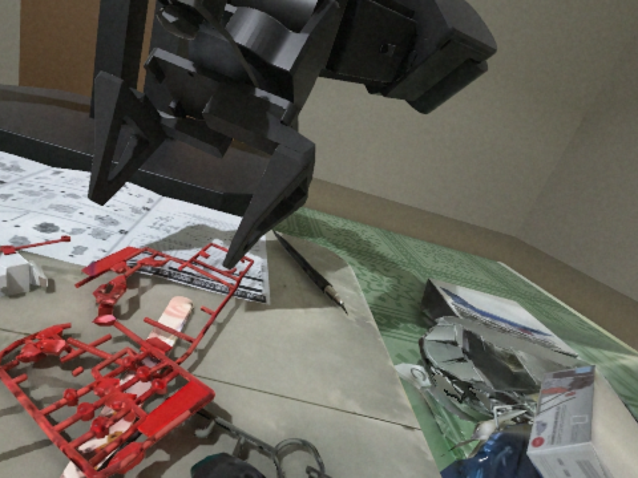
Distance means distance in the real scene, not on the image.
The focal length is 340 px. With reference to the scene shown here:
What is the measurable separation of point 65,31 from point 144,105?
191.5 centimetres

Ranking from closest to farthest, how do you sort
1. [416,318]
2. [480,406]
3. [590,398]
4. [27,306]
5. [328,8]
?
[27,306], [328,8], [590,398], [480,406], [416,318]

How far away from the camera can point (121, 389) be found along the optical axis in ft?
0.42

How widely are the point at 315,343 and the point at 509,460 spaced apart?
244 mm

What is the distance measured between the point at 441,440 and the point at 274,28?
56.1 centimetres

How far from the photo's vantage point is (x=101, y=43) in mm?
579

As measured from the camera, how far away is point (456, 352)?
59.9cm

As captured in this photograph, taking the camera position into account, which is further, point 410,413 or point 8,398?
point 410,413

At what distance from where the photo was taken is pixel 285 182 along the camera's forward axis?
19.0 centimetres

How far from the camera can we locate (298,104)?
9.69 inches

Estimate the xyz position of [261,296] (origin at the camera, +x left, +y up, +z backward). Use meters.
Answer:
(0.045, -0.044, -0.256)

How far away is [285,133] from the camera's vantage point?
0.19 meters

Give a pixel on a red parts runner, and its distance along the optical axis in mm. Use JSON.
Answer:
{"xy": [112, 298], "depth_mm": 173}

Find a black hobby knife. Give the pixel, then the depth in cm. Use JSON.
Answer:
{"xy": [328, 288], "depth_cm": 29.2}

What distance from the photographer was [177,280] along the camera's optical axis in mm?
231

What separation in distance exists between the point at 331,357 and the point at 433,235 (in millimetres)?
1773

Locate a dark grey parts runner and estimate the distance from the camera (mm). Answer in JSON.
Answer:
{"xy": [231, 468], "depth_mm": 116}

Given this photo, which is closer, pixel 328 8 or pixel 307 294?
pixel 328 8

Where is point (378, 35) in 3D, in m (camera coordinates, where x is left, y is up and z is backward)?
(-0.054, 0.193, -0.330)

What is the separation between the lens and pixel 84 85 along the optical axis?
159.5cm
